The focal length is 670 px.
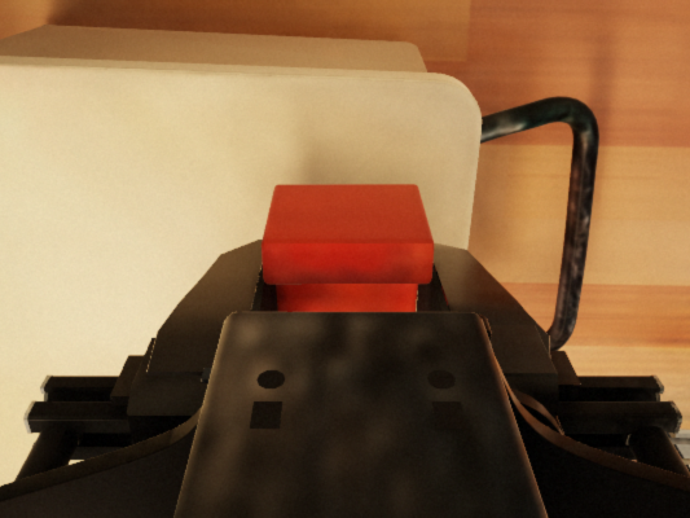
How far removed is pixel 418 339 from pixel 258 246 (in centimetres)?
7.4

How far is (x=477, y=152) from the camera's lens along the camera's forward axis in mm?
155

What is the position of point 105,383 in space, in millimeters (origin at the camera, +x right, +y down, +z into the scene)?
(-38, 20, 107)

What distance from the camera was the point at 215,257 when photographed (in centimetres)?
16.8

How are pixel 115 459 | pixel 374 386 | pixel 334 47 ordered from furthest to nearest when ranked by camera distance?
pixel 334 47
pixel 115 459
pixel 374 386

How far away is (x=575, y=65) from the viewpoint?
24.8cm

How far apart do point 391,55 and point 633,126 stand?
0.347ft

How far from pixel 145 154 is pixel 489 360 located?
0.115 metres

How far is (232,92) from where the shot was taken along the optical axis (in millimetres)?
150

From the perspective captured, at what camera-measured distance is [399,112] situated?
15.1cm

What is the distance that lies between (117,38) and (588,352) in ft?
0.768

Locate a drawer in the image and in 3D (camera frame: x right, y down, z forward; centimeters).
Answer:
(575, 247), at (8.1, -0.4, 23.6)

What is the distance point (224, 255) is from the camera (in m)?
0.133

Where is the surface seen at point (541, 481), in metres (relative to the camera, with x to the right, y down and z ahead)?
(0.024, 0.027, 0.082)

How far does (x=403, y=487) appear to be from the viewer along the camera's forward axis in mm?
51

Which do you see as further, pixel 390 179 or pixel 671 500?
pixel 390 179

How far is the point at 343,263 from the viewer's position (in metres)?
0.117

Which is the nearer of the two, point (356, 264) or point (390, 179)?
point (356, 264)
